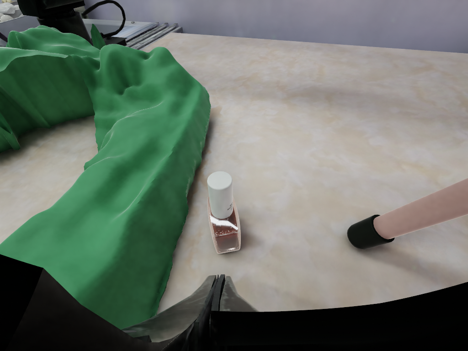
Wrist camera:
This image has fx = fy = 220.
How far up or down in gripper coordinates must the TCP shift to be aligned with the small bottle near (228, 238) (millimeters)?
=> 15 mm down
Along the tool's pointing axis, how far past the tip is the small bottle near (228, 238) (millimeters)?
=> about 39 mm
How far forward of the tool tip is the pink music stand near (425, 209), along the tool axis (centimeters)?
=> about 2.3 cm
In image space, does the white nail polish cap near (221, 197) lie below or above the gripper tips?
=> above
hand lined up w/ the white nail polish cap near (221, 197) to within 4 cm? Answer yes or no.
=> yes
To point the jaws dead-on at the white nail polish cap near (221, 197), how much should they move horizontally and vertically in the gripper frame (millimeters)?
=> 1 mm left; 19 mm up
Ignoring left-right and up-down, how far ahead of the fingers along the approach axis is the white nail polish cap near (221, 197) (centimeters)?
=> about 3.9 cm
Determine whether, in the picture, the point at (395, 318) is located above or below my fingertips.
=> below
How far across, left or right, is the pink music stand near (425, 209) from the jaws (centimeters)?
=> 11.0 cm right
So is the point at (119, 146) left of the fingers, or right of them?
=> left
